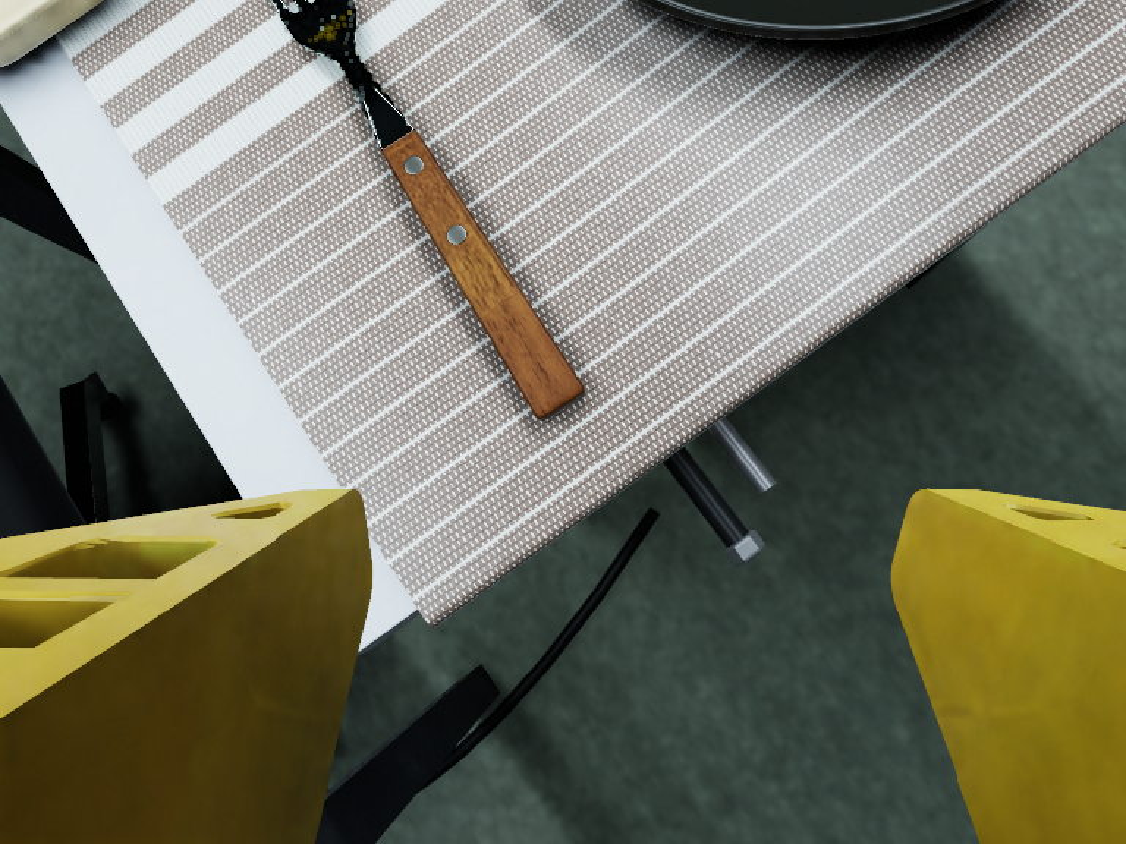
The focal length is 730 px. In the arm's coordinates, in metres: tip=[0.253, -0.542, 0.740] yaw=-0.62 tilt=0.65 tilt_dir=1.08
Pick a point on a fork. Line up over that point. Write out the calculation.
Fork: pixel (513, 339)
Where the gripper would land: (636, 527)
Gap right in the picture ≈ -0.034 m
Gap up in the picture ≈ 0.054 m
Picture right, in the arm's axes = (cos(yaw), sin(yaw)) = (cos(-0.62), sin(-0.62)) = (0.814, -0.581)
Picture up, in the arm's axes = (-sin(yaw), cos(yaw)) = (0.581, 0.814)
Move = gap right × picture right + gap up × picture up = -0.034 × (0.814, -0.581) + 0.054 × (0.581, 0.814) = (0.004, 0.064) m
Target = tip + move = (0.253, -0.542) + (0.004, 0.064) = (0.257, -0.478) m
Length of the move = √(0.004² + 0.064²) = 0.064 m
Lined up to begin with (within 0.02 m)? 0.064 ≥ 0.02, so no
